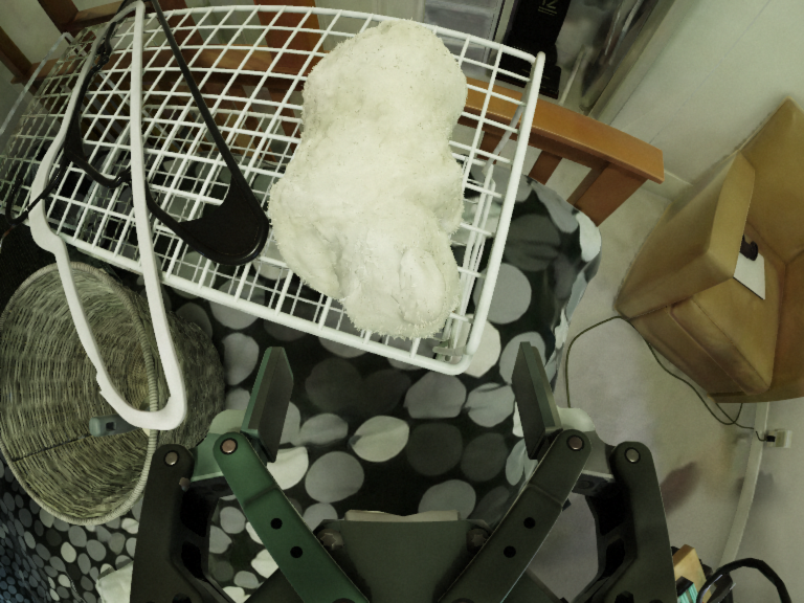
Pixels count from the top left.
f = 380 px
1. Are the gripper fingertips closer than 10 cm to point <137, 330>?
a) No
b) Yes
a
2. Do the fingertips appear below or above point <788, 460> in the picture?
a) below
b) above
b
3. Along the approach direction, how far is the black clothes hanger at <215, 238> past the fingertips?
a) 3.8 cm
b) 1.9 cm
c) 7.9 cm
c
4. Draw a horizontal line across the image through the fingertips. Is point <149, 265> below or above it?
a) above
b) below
a
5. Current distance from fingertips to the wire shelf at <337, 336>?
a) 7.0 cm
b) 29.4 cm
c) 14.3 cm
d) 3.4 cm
a
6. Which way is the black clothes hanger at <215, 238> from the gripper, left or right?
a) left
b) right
a
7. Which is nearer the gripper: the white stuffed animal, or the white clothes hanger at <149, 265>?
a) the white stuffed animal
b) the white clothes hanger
a
